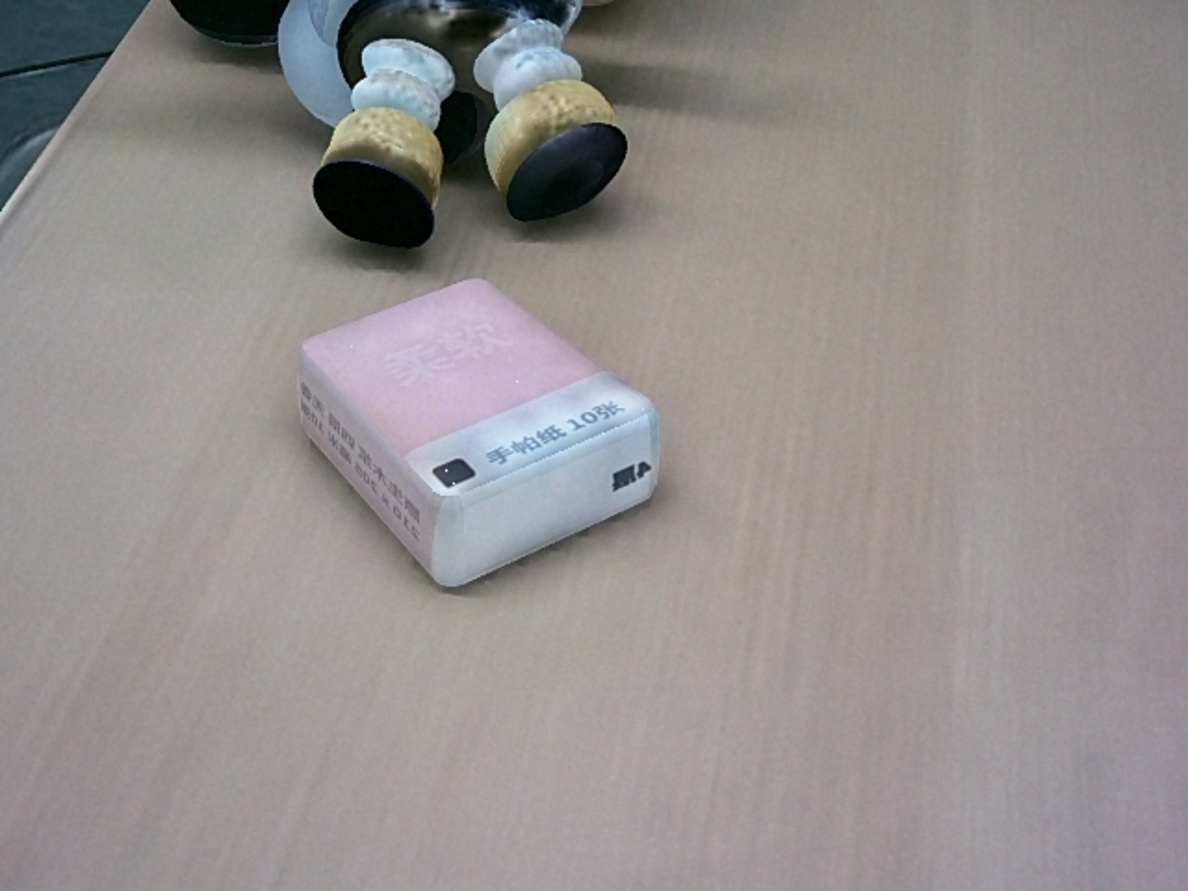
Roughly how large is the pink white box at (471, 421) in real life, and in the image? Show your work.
Real span ≈ 6.4 cm
Edge pixels: (347, 479), (599, 363)
Span in pixels = √((599 - 347)² + (479 - 363)²) = 277 px
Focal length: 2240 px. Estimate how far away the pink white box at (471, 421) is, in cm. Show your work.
Depth = focal length × real span / span in pixels = 2240 × 6.4 / 277 = 51.8 cm
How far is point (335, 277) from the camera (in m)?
0.59
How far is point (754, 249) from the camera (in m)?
0.61
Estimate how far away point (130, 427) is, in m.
0.53
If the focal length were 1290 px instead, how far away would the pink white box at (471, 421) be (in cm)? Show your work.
Depth = focal length × real span / span in pixels = 1290 × 6.4 / 277 = 29.8 cm
